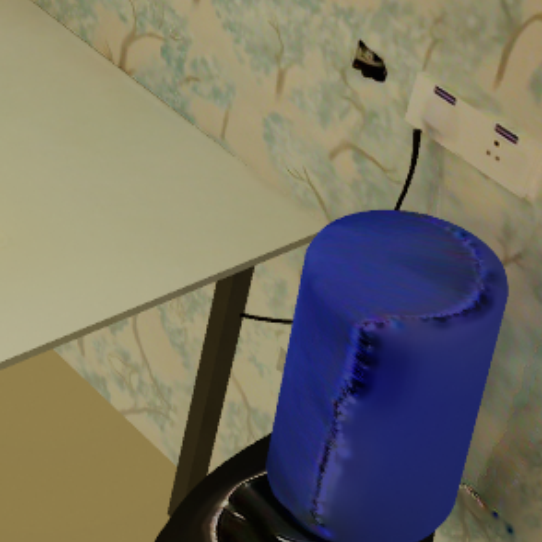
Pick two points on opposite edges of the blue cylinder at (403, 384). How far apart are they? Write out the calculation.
Actual span ≈ 26.7 cm
Edges: (285, 355), (480, 403)
Span in the image = √((480 - 285)² + (403 - 355)²) = 201 px
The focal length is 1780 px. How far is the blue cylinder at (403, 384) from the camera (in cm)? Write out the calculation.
Depth = focal length × actual span / span in the image = 1780 × 26.7 / 201 = 236.4 cm
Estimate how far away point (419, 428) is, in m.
2.355
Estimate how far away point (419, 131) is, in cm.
259.7
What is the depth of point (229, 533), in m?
2.591
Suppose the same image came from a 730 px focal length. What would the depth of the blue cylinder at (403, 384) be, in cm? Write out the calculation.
Depth = focal length × actual span / span in the image = 730 × 26.7 / 201 = 97.0 cm
